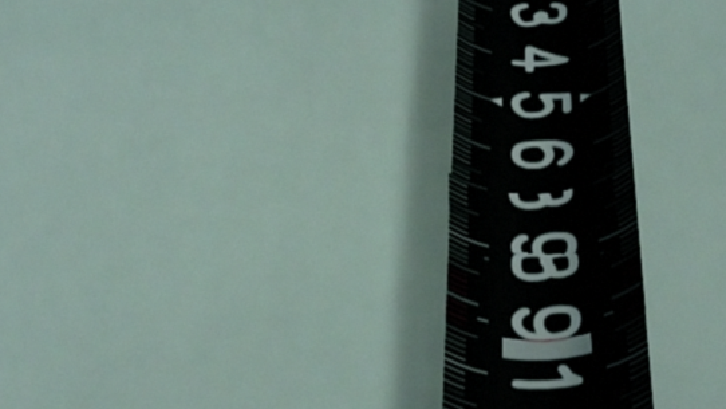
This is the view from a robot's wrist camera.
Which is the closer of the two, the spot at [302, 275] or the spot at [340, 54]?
the spot at [302, 275]
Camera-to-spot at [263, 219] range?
approx. 0.280 meters
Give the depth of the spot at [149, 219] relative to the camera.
approx. 0.284 meters
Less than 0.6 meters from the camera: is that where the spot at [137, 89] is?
yep
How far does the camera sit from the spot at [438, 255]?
approx. 0.267 meters
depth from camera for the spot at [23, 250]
approx. 0.281 meters
